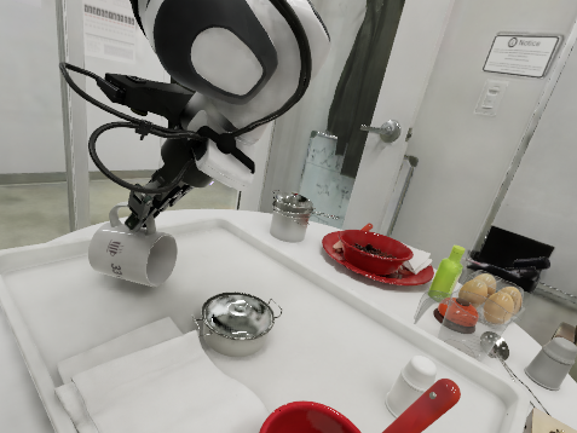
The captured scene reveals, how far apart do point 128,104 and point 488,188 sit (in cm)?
135.7

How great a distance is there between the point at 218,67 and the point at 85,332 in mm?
356

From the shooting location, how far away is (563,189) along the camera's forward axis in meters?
1.17

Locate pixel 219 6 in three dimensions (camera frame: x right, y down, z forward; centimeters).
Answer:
(-5.4, -15.6, 25.4)

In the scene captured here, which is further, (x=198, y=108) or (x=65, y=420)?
(x=198, y=108)

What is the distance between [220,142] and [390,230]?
4.484 feet

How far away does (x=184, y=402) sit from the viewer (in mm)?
315

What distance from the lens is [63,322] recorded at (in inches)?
16.01

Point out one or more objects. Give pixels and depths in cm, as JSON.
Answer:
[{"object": "white mug", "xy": [108, 254], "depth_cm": 45.1}, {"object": "red-handled utensil", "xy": [436, 400], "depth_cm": 22.5}, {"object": "green bottle", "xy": [440, 282], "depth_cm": 65.7}, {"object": "grey pepper shaker", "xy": [559, 364], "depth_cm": 47.8}, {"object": "clear measuring cup", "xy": [468, 319], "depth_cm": 47.9}, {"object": "white folded cloth", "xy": [153, 416], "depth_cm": 29.3}]

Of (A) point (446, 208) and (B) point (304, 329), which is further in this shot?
(A) point (446, 208)

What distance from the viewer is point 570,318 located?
3.946 feet

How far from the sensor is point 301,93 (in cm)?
31.4

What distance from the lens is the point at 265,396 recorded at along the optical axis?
36.5 centimetres

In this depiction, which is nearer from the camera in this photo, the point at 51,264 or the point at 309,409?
the point at 309,409

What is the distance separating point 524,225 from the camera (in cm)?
125.3

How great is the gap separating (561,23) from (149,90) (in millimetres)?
1382

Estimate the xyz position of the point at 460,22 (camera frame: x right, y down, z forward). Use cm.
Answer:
(64.5, -73.3, 133.2)

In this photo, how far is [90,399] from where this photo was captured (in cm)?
28.5
